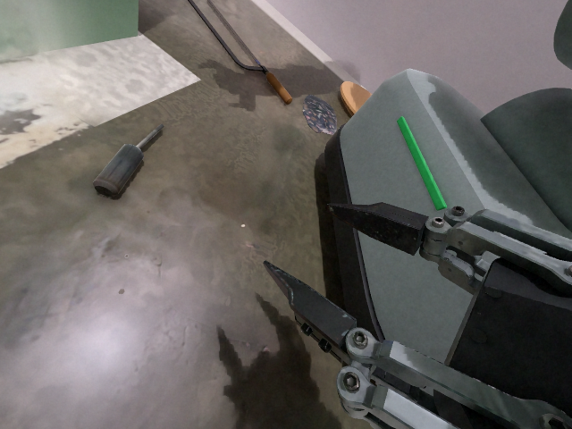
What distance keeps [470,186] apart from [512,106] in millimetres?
185

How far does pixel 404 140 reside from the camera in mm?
309

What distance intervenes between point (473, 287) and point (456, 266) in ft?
0.04

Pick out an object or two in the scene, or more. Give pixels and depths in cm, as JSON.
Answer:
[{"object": "dark grey handled screwdriver", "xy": [127, 155], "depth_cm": 29.6}, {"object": "hacksaw", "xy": [271, 79], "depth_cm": 61.9}]

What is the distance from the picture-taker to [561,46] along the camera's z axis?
247 millimetres

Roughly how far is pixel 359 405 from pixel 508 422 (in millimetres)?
35

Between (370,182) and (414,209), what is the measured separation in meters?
0.09

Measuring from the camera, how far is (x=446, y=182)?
0.818 feet

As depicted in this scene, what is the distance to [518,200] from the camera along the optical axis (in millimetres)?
223

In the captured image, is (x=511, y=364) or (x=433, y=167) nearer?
(x=511, y=364)

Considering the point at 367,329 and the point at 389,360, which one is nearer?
the point at 389,360

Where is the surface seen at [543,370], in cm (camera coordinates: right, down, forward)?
(7.3, 4.4, 6.4)

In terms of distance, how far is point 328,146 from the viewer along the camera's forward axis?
19.13 inches

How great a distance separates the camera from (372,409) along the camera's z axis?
66mm

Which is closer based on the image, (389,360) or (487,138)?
(389,360)

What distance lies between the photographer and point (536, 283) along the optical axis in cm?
8.2

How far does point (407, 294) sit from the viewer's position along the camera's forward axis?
249 mm

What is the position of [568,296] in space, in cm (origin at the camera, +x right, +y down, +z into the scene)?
(9.6, 2.8, 7.7)
